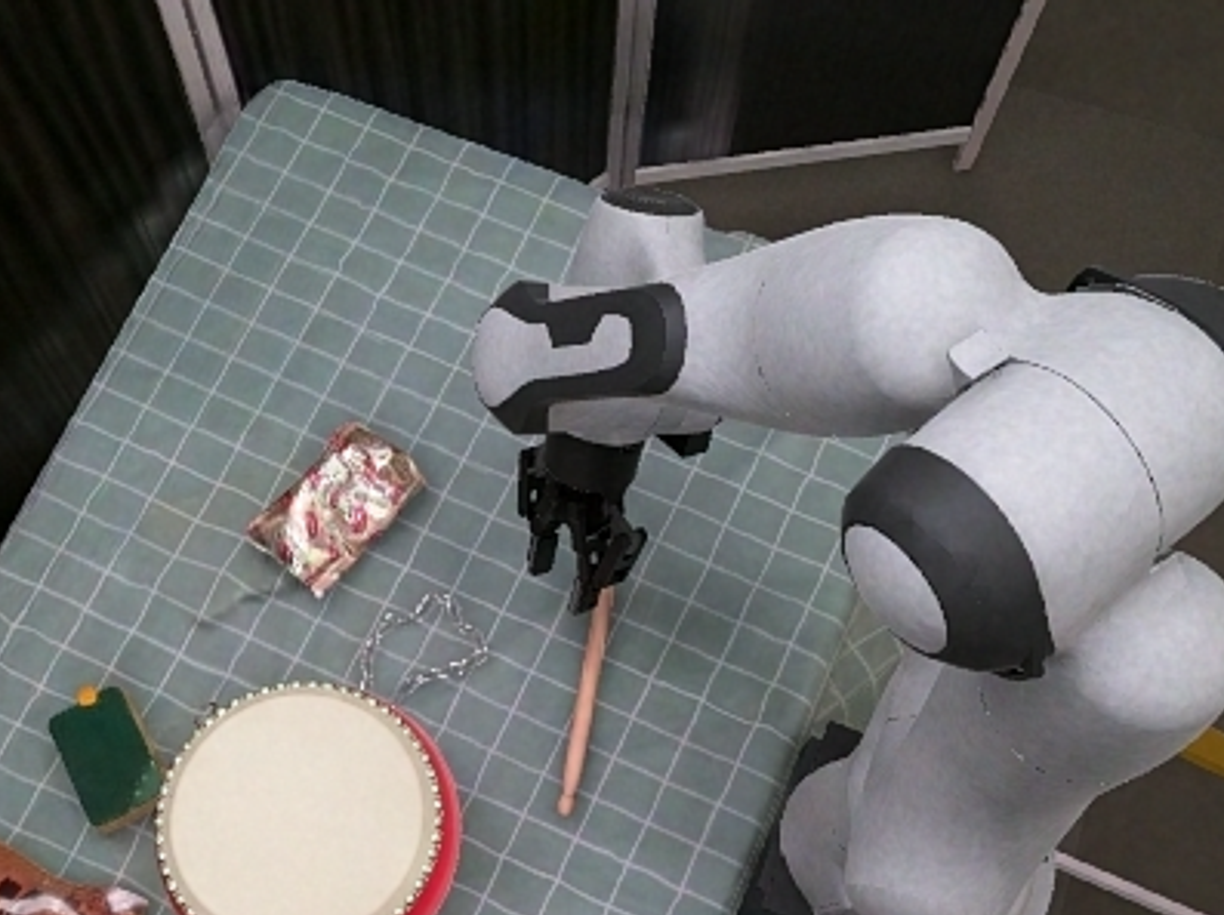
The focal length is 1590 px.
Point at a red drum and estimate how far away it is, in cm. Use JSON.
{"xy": [331, 839], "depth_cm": 120.4}
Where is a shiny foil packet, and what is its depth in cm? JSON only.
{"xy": [365, 485], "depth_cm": 139.9}
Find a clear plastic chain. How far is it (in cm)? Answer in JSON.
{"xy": [433, 676], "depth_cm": 137.1}
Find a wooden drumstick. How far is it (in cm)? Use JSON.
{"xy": [581, 725], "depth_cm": 134.7}
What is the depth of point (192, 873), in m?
1.199
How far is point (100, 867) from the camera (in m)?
1.339
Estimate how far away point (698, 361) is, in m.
0.847
